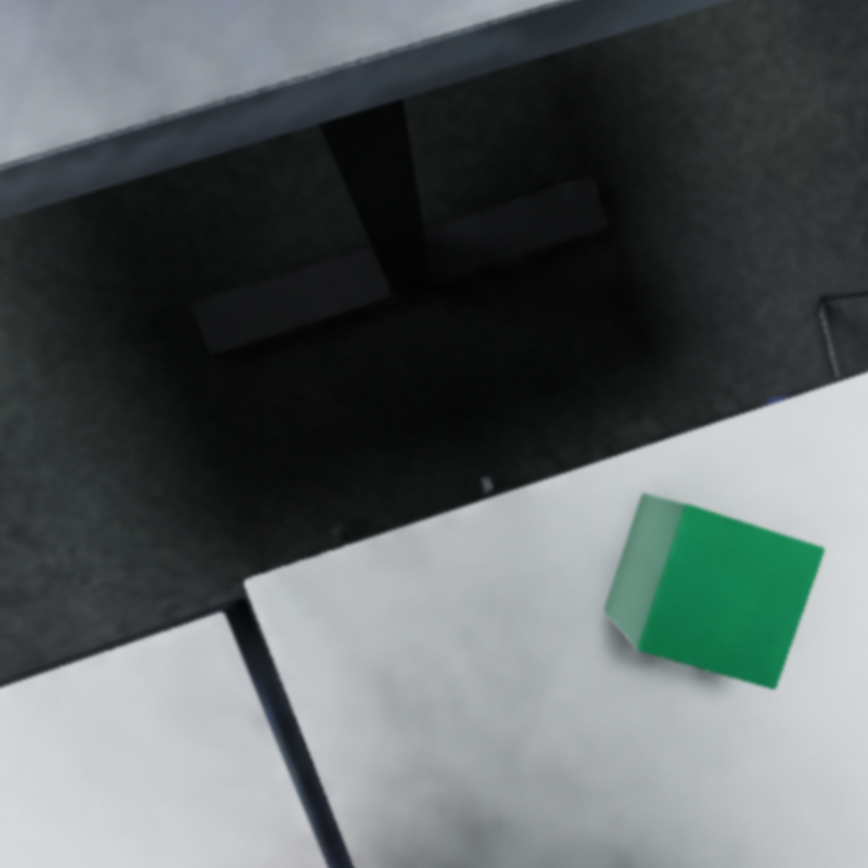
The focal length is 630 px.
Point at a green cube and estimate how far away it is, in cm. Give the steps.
Position in the image: (674, 561)
Endpoints: (619, 563), (800, 621)
Size in pixels = sqrt((800 - 619)^2 + (621 - 563)^2) = 190 px
Actual size: about 6.6 cm
Depth = focal length * actual size / size in pixels = 630 * 6.6 / 190 = 21.9 cm
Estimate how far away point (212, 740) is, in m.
0.241
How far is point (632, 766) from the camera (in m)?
0.259
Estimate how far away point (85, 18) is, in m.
0.199
